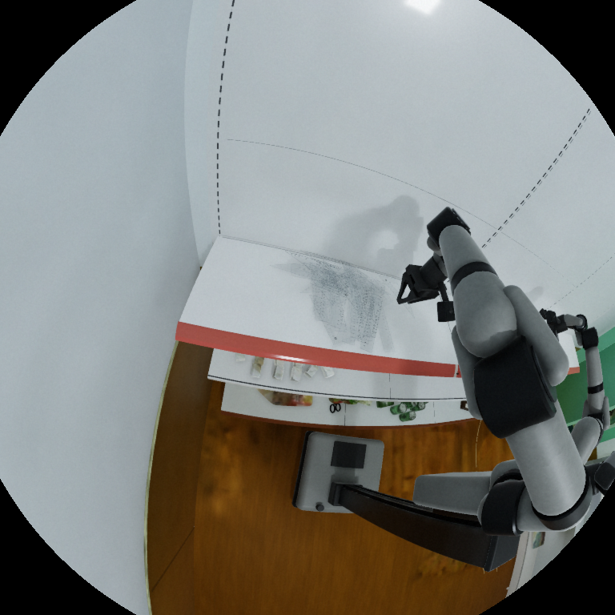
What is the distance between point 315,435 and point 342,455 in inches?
7.56

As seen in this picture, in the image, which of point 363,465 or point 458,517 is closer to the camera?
point 458,517

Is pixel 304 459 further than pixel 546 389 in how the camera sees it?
Yes

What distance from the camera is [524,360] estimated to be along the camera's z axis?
5.35 inches

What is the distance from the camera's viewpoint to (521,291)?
6.62 inches

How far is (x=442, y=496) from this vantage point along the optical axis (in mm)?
394

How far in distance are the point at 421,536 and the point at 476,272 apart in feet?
2.30

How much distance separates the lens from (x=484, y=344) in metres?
0.18

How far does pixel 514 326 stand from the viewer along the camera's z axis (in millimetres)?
164

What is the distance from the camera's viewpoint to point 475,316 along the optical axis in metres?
0.18

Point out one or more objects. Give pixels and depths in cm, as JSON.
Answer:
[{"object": "translucent speckled sheet", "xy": [334, 287], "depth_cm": 57.8}]

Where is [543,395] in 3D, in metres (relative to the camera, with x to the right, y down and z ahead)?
(0.183, 0.069, 0.115)

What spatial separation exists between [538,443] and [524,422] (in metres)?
0.04

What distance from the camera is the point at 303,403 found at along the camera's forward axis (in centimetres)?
130.4

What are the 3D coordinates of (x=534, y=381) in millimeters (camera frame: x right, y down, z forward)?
(175, 57, 122)

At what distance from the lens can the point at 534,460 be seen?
12.1 cm

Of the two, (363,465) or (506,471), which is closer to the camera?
(506,471)

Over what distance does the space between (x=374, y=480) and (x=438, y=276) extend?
1.26m
